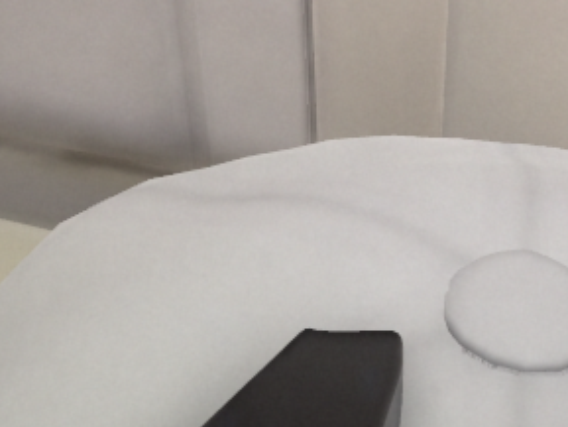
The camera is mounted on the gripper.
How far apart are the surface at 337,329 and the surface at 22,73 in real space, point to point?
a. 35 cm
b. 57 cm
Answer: b. 57 cm
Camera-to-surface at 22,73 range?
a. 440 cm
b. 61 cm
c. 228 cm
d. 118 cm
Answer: b. 61 cm
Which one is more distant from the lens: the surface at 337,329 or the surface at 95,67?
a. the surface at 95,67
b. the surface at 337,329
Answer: a. the surface at 95,67
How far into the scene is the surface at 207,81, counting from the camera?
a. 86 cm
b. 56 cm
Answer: b. 56 cm
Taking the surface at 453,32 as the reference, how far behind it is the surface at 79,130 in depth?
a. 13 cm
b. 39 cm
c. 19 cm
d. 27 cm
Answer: a. 13 cm
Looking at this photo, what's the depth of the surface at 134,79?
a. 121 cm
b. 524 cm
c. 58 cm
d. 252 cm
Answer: c. 58 cm
